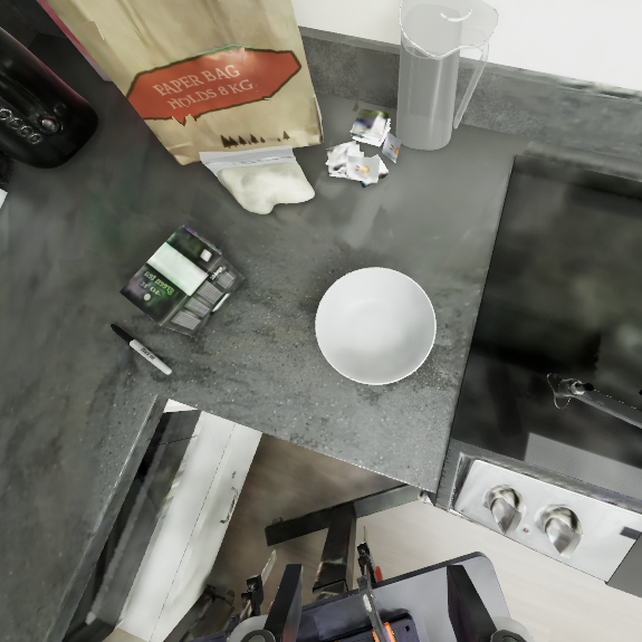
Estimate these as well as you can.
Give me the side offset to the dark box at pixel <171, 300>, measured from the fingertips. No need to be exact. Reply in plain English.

That's 27 cm to the left.

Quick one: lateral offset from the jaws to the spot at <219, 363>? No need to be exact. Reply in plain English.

Probably 23 cm to the left.

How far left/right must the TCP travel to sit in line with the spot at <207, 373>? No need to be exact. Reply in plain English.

From here, 25 cm to the left.

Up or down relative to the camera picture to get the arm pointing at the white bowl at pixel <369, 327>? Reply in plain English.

Looks like up.

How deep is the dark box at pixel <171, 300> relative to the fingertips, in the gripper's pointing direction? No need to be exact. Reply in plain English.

26 cm more.

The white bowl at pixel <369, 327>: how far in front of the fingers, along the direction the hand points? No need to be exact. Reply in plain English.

34 cm.

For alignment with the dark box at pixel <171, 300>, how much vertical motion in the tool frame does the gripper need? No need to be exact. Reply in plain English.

I'd say 19 cm up.

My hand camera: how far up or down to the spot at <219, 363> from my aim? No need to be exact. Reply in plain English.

10 cm up in the wrist view.

